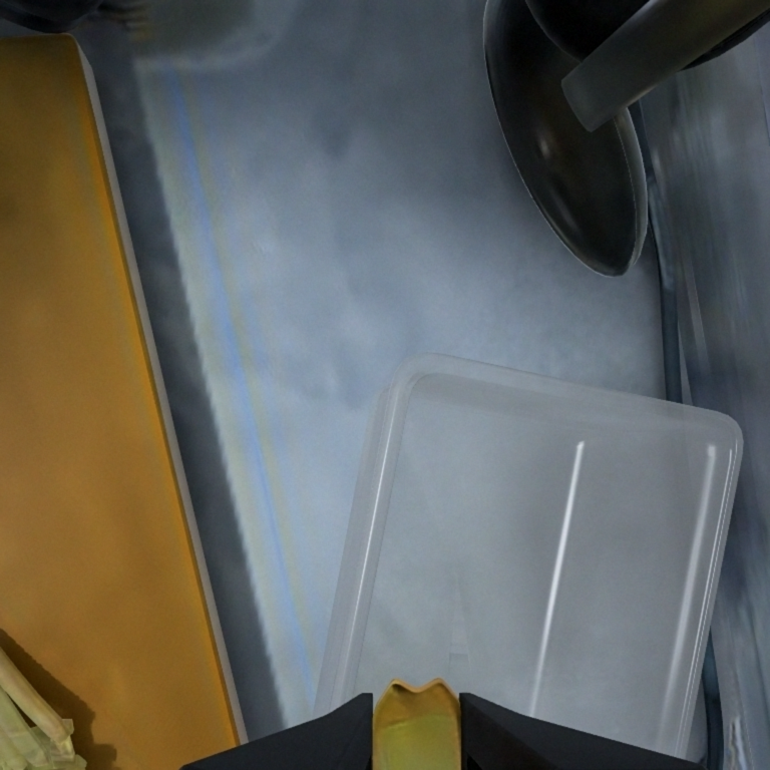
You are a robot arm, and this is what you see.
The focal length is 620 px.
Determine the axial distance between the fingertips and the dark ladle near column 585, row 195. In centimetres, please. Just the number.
7.3
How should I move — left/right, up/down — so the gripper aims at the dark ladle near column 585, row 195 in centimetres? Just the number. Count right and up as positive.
+6.1, +14.0
